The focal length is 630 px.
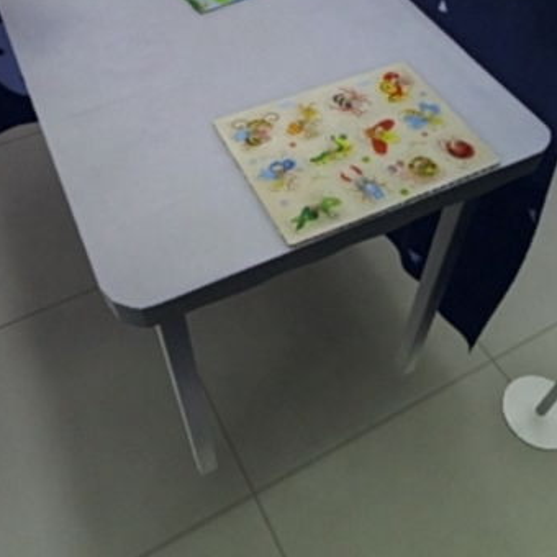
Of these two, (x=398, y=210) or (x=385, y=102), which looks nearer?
(x=398, y=210)

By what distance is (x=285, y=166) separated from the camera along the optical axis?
0.768 metres

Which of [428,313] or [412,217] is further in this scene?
[428,313]

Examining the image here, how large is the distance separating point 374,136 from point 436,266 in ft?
1.162

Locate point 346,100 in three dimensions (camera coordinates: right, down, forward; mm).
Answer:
(93, -240, 827)

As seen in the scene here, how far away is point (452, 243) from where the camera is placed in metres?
1.015

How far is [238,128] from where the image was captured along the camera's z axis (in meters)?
0.804

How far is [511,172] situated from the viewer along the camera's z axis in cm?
80.2

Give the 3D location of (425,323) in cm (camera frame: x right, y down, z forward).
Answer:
(28.7, 8.3, 123.8)

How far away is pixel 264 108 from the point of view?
32.48 inches

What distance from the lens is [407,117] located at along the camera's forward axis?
0.817 metres

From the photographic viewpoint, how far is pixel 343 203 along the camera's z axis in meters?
0.735

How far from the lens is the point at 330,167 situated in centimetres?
76.7

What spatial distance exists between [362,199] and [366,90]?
0.197 metres

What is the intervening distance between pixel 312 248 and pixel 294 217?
0.041m

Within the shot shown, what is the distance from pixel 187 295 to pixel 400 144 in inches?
13.04
